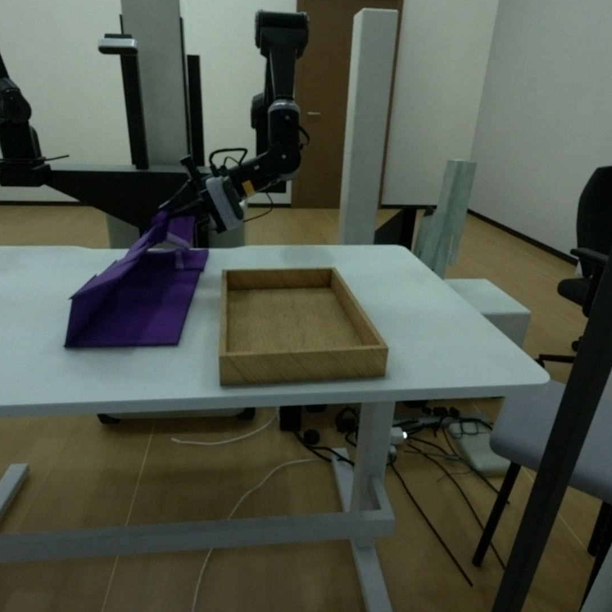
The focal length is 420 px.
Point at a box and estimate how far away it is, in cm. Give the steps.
Position in the image: (339, 335)
Edge pixels: (219, 327), (371, 321)
Apparent span = √((371 - 219)² + (327 - 321)²) = 152 px
Actual span ≈ 21.1 cm
Depth = focal length · actual span / apparent span = 420 · 21.1 / 152 = 58.3 cm
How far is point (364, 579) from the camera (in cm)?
98.7
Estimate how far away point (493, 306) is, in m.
1.545
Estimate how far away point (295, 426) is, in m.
1.477
